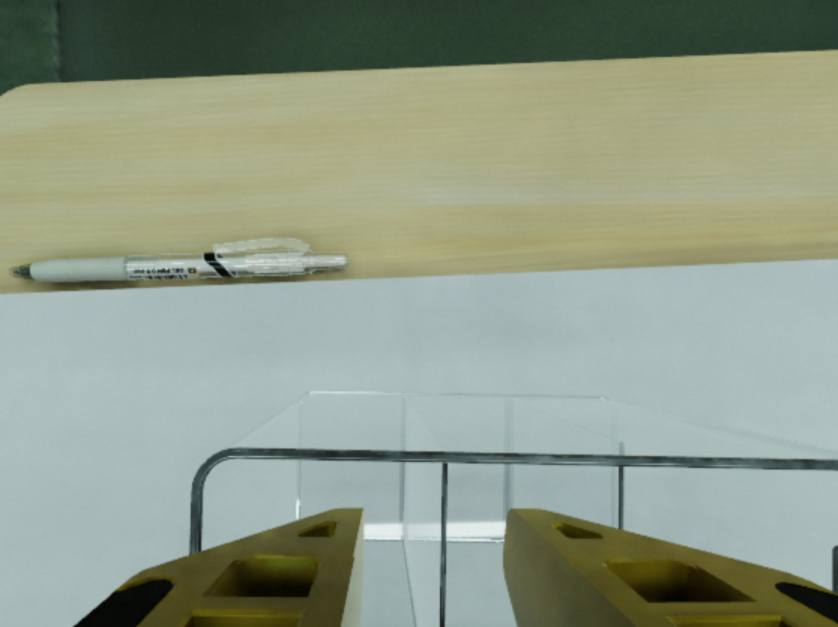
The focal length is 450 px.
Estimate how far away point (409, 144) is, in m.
0.200
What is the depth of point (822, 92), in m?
0.201
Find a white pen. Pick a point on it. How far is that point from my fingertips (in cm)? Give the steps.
Where the fingertips would meet: pixel (432, 533), depth ~ 7.9 cm
White pen: pixel (201, 263), depth ~ 18.8 cm
Forward = object depth - fingertip depth = 18.8 - 7.9 = 10.9 cm
Right of the fingertips ~ -8.3 cm
Down from the fingertips ~ -6.4 cm
Total distance = sqrt(forward**2 + right**2 + down**2) = sqrt(10.9**2 + (-8.3)**2 + (-6.4)**2) = 15.1 cm
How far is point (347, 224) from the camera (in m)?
0.199
